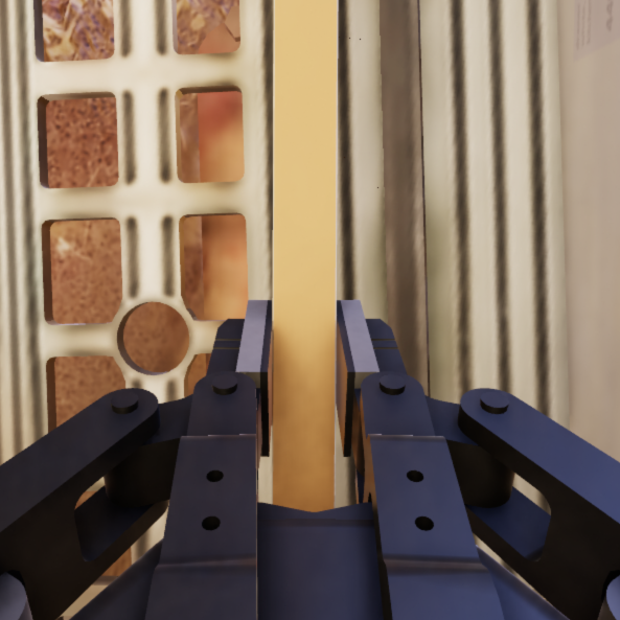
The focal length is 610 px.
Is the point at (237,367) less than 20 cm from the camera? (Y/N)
Y
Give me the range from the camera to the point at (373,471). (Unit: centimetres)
9.2
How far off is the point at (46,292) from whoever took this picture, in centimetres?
28.0
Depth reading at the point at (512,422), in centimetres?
11.1
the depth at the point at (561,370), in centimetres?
27.2
